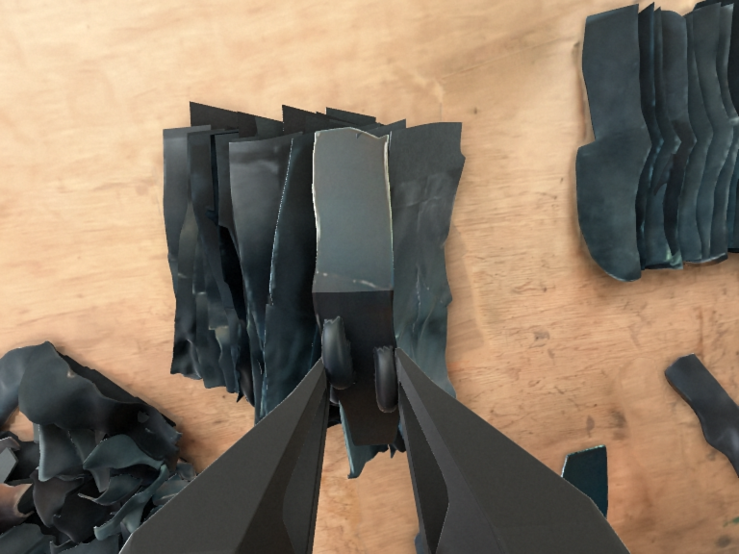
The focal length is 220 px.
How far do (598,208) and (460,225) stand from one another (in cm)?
11.6

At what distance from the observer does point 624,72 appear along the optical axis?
0.182 metres

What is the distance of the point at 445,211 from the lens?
0.600ft

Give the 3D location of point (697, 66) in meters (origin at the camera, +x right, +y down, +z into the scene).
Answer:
(0.275, -0.176, 0.187)

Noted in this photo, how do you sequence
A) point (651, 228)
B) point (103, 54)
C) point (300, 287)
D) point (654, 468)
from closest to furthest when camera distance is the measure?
1. point (300, 287)
2. point (103, 54)
3. point (651, 228)
4. point (654, 468)

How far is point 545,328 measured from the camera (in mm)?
216

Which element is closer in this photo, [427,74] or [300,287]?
[300,287]

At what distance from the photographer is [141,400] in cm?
20.9

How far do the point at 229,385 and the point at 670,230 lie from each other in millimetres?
402

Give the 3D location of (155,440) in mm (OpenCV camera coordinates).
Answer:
(-197, 151, 206)

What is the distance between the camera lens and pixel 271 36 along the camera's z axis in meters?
0.179

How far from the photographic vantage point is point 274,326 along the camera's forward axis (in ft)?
0.474

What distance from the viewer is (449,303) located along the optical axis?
0.205 meters

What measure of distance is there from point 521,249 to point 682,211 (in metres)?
0.140

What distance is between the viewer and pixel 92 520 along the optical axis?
190 millimetres

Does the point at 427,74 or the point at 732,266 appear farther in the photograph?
the point at 732,266

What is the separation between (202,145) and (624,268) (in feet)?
1.128
